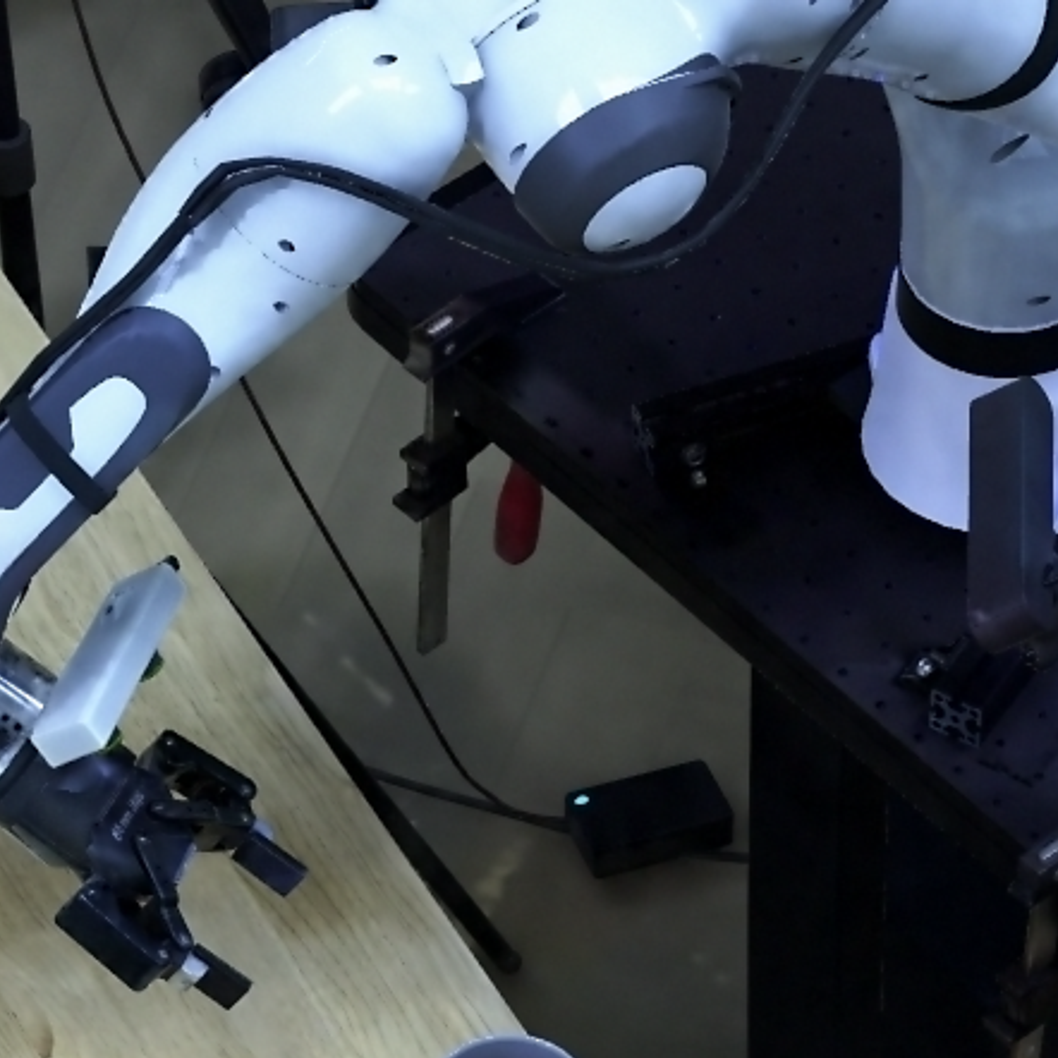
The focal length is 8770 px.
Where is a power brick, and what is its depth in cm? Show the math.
Position in the image: (700, 812)
Edge pixels: (572, 838), (727, 799)
Span in the image = √((727 − 572)² + (838 − 799)²) = 160 px
Real span ≈ 10.3 cm
Distance = focal length × real span ÷ span in the image = 8770 × 10.3 ÷ 160 = 564.6 cm
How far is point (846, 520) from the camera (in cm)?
472.5
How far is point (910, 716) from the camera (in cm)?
463.1
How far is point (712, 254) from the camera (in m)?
4.860
